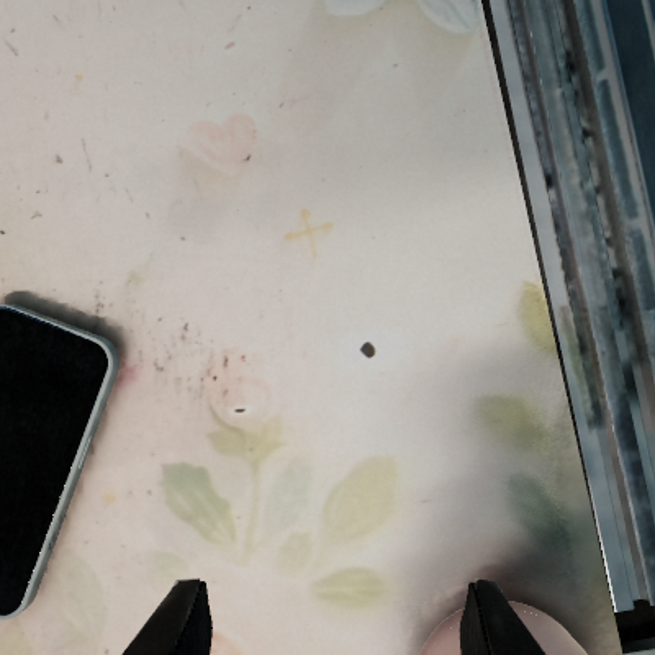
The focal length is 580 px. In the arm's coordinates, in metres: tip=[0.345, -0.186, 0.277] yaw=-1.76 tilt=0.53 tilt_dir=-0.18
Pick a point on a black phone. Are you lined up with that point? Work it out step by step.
Black phone: pixel (0, 518)
Going straight down, the gripper lands at: (338, 429)
Error right in the image ≈ -0.170 m
Error up in the image ≈ -0.043 m
Image right, in the arm's axes = (cos(yaw), sin(yaw)) = (cos(-1.76), sin(-1.76)) = (-0.188, -0.982)
Image up, in the arm's axes = (-sin(yaw), cos(yaw)) = (0.982, -0.188)
Move = error right × image right + error up × image up = -0.170 × (-0.188, -0.982) + (-0.043) × (0.982, -0.188) = (-0.010, 0.175) m
New position = tip + move = (0.345, -0.186) + (-0.010, 0.175) = (0.335, -0.011) m
Length of the move = √((-0.010)² + 0.175²) = 0.175 m
Lined up (within 0.02 m)? 0.175 ≥ 0.02, so no
